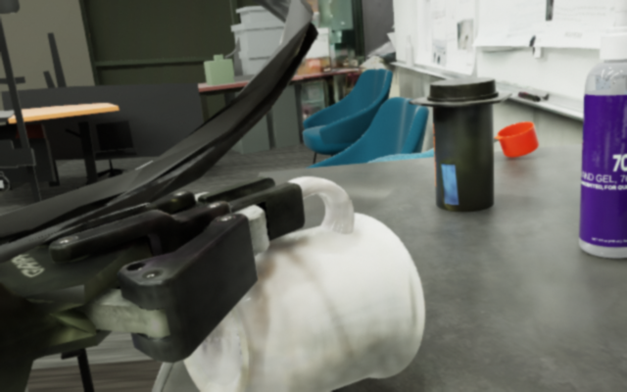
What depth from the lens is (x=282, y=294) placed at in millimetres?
239

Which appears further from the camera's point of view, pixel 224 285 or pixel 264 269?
pixel 264 269

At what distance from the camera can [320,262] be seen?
0.851 ft

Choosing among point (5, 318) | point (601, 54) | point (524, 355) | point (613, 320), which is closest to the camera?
point (5, 318)

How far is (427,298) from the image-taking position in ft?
1.383

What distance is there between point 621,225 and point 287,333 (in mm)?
333

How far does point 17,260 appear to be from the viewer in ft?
0.645

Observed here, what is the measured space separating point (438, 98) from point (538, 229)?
0.540 ft

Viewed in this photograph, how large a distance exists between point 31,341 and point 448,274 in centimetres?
34.9

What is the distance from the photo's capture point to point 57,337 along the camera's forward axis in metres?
0.173

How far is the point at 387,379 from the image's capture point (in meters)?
0.327

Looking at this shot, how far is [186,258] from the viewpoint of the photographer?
0.578 ft

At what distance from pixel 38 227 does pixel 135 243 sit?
99mm

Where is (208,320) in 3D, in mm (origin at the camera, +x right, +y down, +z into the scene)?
(-34, 40, 181)

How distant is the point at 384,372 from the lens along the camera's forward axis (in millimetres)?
292

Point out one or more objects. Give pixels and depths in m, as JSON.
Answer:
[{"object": "red measuring scoop", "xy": [516, 143], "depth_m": 0.809}, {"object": "dark cylinder", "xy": [470, 168], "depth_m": 0.593}]

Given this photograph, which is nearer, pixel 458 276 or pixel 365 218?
pixel 365 218

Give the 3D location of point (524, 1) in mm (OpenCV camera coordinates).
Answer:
(635, -585, 1703)
